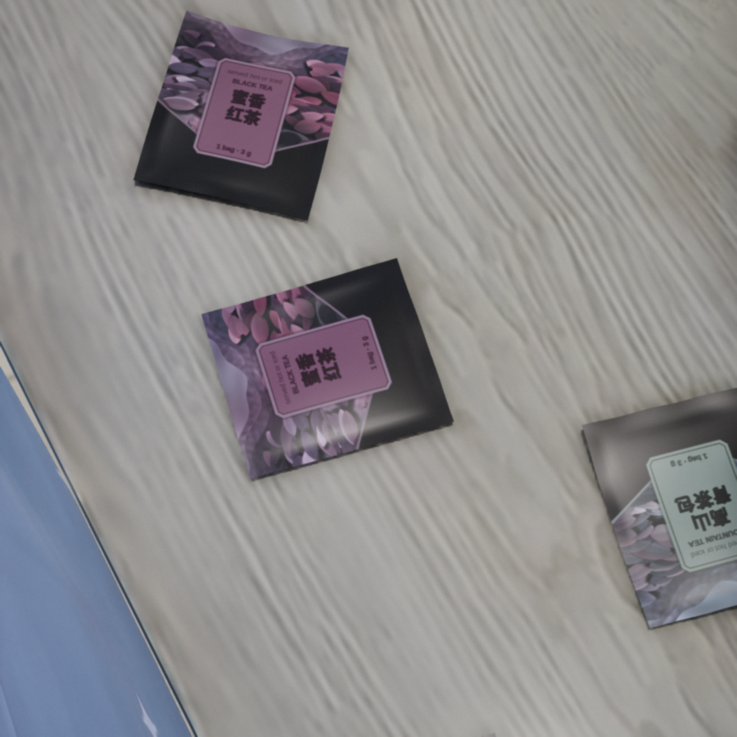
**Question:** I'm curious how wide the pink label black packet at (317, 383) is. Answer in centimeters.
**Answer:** 8.9

